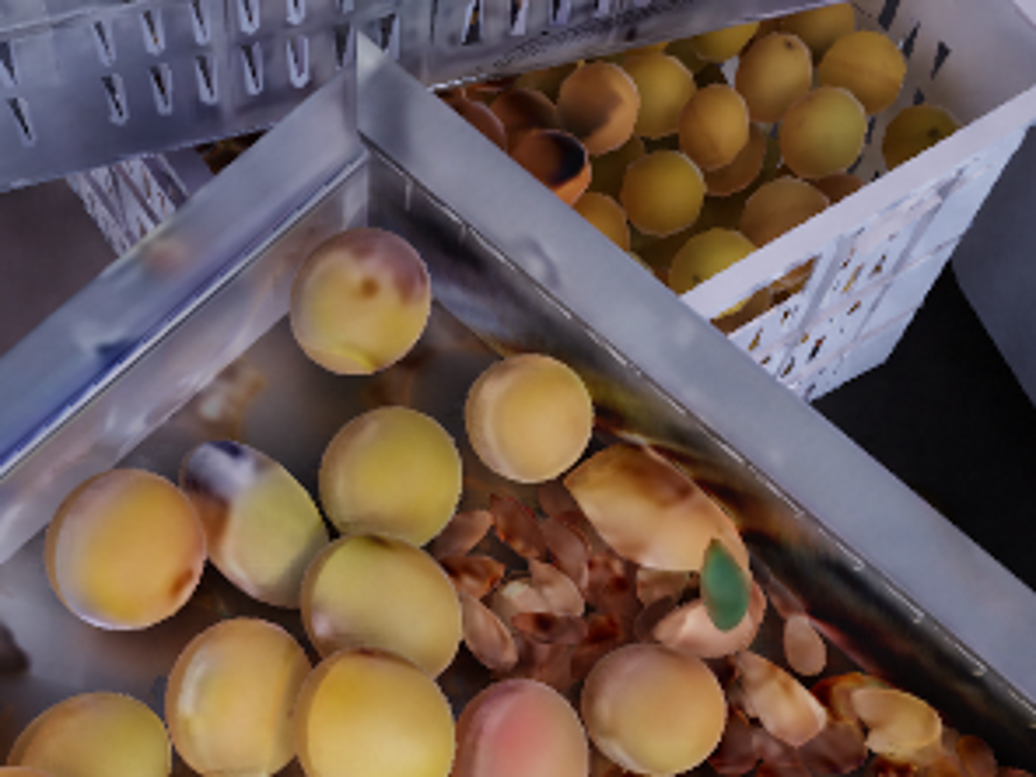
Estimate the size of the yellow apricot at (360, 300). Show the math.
Actual size ≈ 4.2 cm
Edges: (360, 228), (360, 374)
Size in the image = 374 − 228 = 146 px
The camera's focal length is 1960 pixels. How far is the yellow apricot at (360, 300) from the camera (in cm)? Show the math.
Distance from the camera = focal length × actual size / size in the image = 1960 × 4.2 / 146 = 56.4 cm
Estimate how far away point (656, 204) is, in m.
0.850
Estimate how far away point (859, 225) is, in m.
0.778
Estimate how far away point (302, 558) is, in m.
0.540
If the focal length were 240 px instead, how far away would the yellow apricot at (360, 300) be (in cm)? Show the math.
Distance from the camera = focal length × actual size / size in the image = 240 × 4.2 / 146 = 6.9 cm
